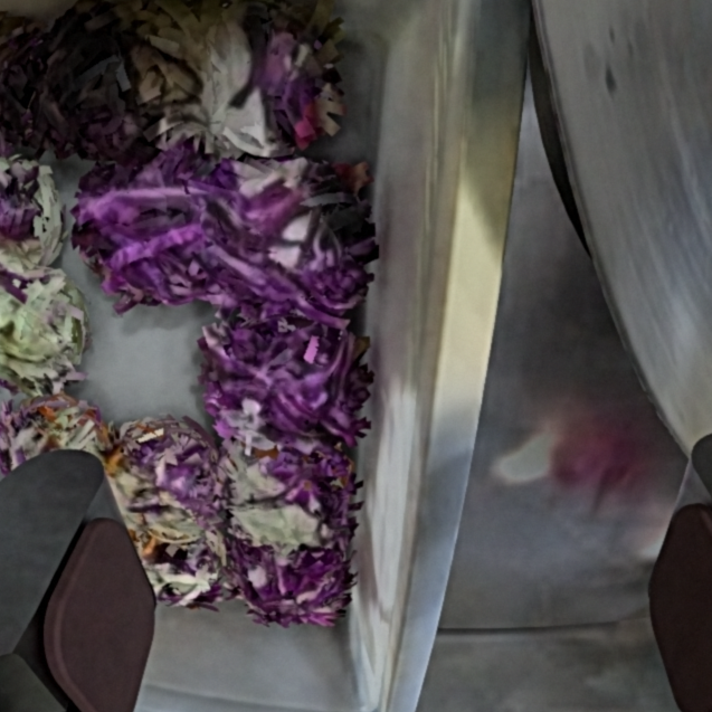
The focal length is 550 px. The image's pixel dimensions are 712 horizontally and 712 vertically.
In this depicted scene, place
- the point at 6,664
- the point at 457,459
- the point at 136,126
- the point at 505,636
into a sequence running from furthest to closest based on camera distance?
1. the point at 505,636
2. the point at 136,126
3. the point at 457,459
4. the point at 6,664

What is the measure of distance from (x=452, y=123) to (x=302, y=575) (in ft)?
0.783

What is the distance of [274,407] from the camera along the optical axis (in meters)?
0.227

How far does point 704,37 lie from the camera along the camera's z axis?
0.153 meters

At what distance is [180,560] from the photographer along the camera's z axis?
0.282 metres

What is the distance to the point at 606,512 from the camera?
0.312 meters

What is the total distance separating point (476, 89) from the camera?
0.114 m

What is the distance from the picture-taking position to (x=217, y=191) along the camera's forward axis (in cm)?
19.5

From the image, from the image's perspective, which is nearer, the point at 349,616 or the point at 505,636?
the point at 349,616

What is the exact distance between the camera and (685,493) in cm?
7.9

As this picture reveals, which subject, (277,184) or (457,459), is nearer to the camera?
(457,459)

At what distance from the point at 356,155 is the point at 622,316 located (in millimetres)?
149

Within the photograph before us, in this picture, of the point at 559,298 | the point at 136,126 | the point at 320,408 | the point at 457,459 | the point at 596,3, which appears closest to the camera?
the point at 596,3

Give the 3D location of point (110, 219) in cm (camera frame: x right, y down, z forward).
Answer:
(-9.7, -5.1, 19.7)

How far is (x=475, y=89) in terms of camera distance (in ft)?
0.375

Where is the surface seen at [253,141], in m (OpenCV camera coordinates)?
(-0.038, -0.076, 0.185)

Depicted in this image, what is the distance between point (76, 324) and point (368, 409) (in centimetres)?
14.8

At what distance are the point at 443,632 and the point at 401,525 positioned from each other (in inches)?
8.51

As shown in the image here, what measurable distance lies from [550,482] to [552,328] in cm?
9.9

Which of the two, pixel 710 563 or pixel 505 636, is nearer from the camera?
pixel 710 563

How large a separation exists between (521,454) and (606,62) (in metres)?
0.222

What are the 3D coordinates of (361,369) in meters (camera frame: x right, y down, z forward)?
(0.002, 0.005, 0.226)

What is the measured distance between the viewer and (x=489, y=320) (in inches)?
5.54
